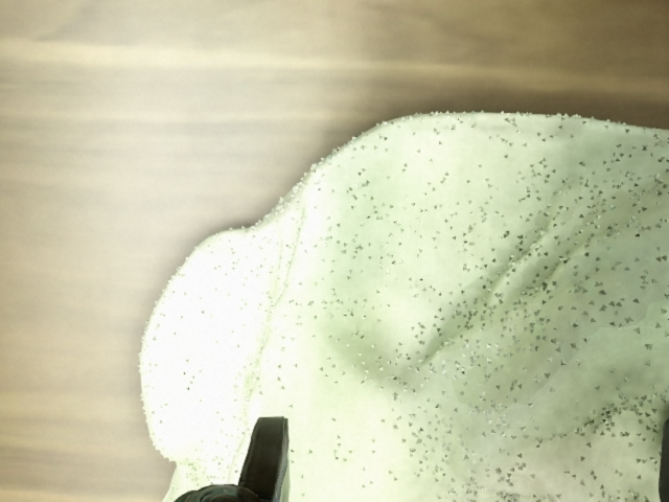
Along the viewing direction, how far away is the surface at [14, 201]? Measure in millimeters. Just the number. 246
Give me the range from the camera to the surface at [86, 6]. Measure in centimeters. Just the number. 23.4
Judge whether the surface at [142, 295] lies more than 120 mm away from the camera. Yes
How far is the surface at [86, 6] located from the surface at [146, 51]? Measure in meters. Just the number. 0.025
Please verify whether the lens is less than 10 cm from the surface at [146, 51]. No
